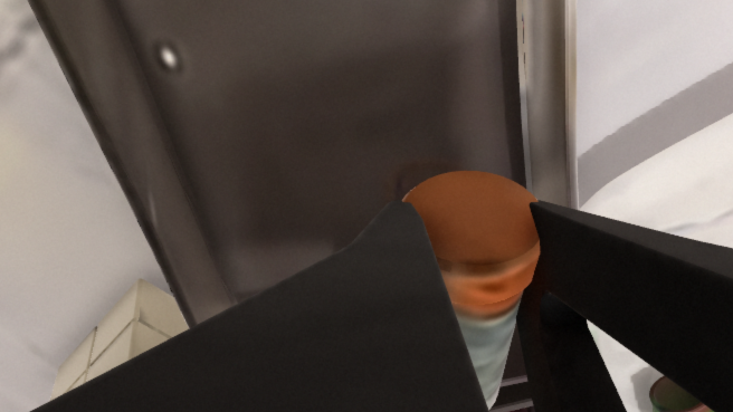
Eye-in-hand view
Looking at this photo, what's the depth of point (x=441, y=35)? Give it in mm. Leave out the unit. 120
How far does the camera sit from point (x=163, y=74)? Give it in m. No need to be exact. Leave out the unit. 0.12
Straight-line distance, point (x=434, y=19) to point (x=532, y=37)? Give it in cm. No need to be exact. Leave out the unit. 2
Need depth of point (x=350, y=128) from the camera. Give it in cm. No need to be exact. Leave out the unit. 13
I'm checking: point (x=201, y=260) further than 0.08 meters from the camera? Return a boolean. True
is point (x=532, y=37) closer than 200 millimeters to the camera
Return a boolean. True
